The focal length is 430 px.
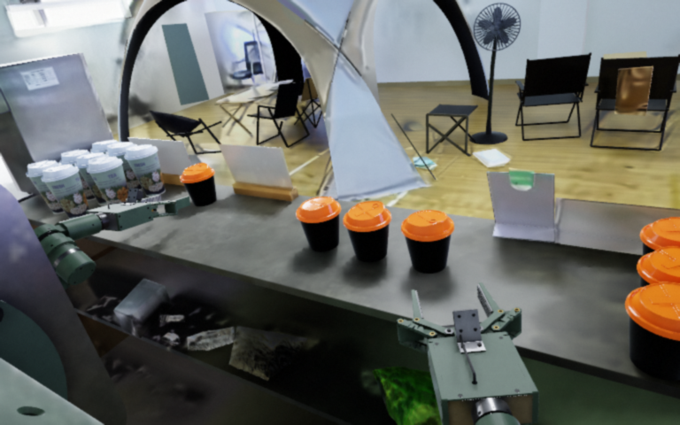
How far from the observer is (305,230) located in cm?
88.5

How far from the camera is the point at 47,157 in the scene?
1319 mm

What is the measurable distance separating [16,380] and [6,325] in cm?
5.7

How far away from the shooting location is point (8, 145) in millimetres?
1323

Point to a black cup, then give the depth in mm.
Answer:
[205, 188], 1175 mm

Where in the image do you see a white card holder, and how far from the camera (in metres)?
[529,208], 0.831 metres

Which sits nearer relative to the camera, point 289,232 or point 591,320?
point 591,320

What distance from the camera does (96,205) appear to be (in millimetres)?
1313

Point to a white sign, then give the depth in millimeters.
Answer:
(266, 163), 1139 millimeters

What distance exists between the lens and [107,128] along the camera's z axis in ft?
4.819

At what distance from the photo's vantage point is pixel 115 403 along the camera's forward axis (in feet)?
0.806

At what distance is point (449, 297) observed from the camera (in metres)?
0.720

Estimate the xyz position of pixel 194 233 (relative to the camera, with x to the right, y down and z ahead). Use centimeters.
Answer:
(-35.5, 5.1, 105.9)

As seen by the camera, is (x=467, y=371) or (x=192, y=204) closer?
(x=467, y=371)

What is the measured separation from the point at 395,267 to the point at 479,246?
0.172 metres

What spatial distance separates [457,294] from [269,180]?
2.062ft

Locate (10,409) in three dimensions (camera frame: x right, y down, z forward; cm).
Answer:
(-9.0, 5.3, 11.8)

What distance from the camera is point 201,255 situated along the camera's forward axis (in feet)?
3.143

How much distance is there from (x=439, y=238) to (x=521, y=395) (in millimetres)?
348

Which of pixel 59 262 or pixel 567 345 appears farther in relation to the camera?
pixel 59 262
